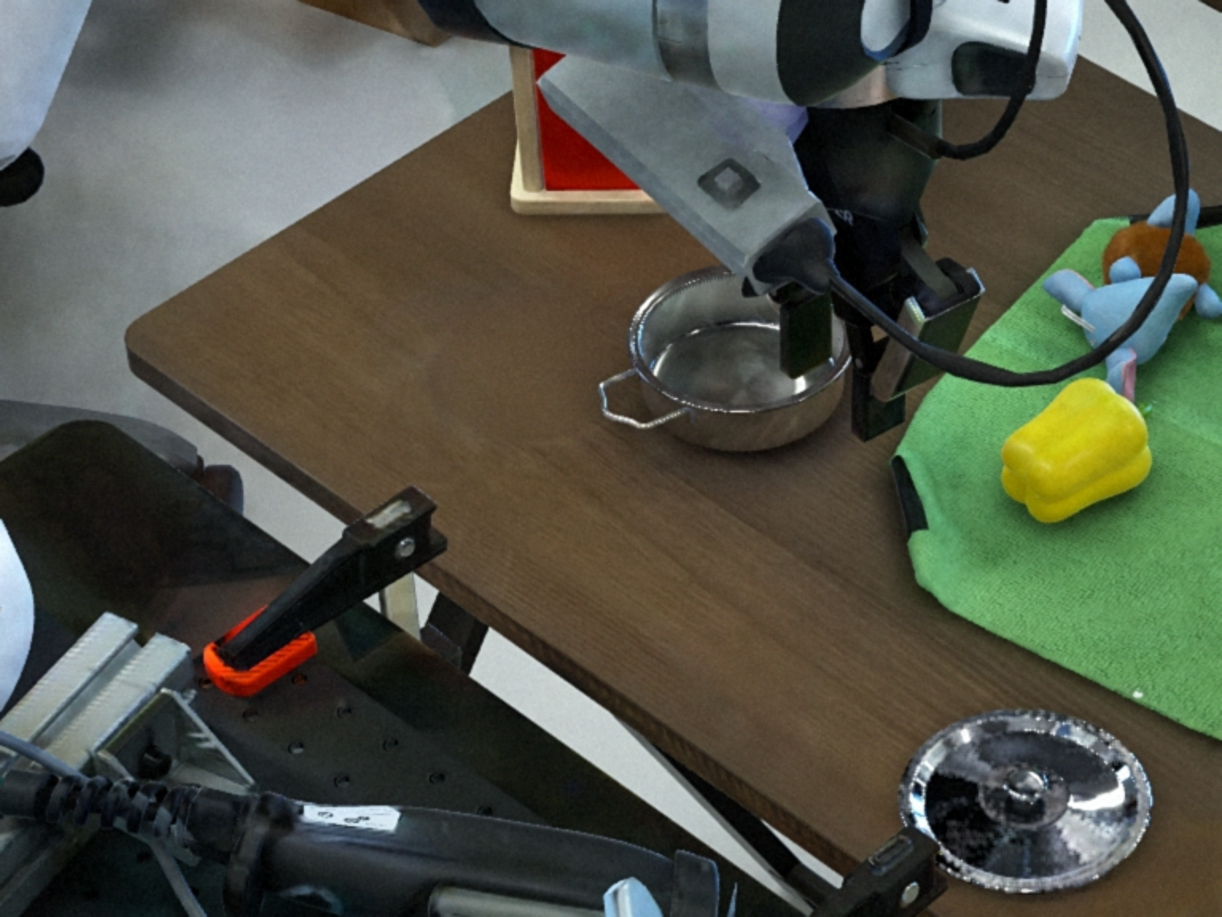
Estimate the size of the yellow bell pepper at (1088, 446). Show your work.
Real size ≈ 6.1 cm
Edges: (1024, 503), (1135, 406)
Apparent size = sqrt((1135 - 1024)^2 + (503 - 406)^2) = 147 px
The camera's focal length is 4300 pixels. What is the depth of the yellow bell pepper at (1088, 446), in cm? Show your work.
Depth = focal length * real size / apparent size = 4300 * 6.1 / 147 = 178.4 cm
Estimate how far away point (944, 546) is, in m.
1.789
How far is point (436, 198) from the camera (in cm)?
199.2
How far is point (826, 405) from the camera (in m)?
1.853
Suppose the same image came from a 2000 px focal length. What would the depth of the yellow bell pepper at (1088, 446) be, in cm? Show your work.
Depth = focal length * real size / apparent size = 2000 * 6.1 / 147 = 83.0 cm
